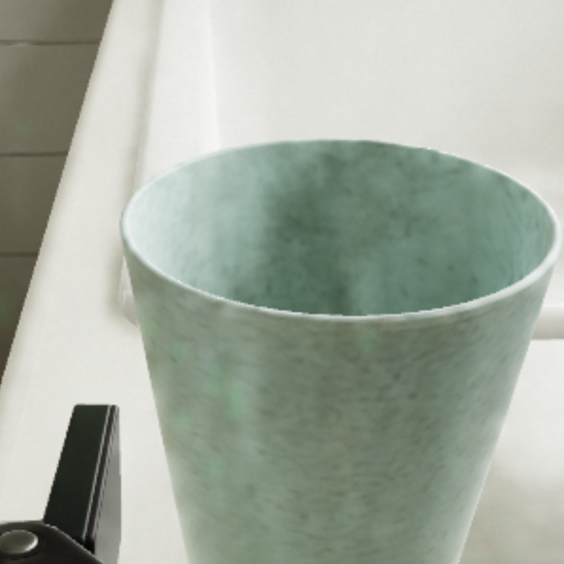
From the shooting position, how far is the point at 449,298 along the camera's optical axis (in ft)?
0.861

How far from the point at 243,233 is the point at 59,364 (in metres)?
0.171

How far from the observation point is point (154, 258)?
241 millimetres

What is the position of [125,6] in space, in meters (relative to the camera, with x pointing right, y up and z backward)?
(-0.133, 0.234, -0.909)

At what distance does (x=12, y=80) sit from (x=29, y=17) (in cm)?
10.8

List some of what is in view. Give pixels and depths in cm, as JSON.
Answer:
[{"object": "pale green cup", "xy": [349, 273], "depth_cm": 27.4}]

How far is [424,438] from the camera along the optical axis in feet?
0.677

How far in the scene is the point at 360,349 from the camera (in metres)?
0.189

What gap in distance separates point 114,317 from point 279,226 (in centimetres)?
19.2

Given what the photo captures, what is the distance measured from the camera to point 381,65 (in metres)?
0.999

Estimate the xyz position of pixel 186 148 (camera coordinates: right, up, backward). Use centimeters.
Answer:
(-5.2, 7.3, -58.7)

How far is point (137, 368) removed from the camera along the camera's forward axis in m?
0.411

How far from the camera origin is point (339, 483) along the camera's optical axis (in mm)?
209

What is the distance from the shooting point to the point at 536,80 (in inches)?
39.99

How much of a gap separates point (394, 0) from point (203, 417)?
821 millimetres
